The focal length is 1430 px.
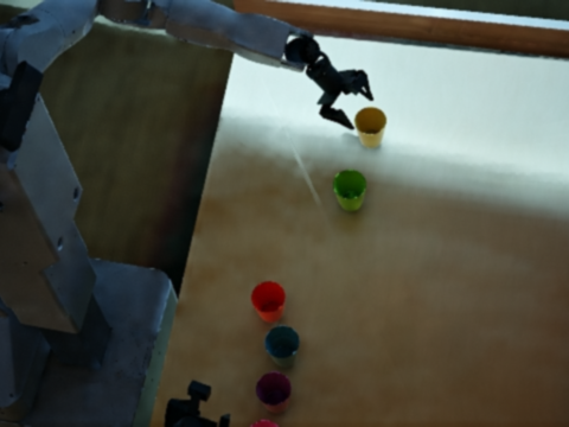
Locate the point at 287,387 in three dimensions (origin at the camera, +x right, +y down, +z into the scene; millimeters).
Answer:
(7, 382, 3138)

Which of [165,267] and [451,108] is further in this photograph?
[165,267]

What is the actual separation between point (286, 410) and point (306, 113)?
0.764 meters

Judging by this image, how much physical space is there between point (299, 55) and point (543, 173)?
648 mm

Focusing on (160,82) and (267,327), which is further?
(160,82)

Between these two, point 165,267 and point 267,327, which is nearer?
point 267,327

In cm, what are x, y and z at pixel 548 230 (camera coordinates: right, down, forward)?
(61.1, 4.0, 330.7)

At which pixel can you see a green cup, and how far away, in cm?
(350,193), 338.9 cm

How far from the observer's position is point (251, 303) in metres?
3.286

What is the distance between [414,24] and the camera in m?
3.568

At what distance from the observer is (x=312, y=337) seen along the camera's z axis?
3.236 meters

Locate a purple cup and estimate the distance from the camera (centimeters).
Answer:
(275,402), 316.9 centimeters

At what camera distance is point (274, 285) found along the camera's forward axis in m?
3.218

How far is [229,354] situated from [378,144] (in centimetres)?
63.1

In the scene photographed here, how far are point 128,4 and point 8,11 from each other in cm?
150.2

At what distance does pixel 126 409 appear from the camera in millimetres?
3727

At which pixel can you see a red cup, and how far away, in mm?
(262, 294), 3248 mm

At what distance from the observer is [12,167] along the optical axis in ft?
8.886

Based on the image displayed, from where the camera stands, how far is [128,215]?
13.960 ft

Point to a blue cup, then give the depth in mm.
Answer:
[287, 338], 3192 mm

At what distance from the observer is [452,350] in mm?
3194

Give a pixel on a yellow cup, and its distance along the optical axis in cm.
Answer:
(370, 126), 345.5 cm
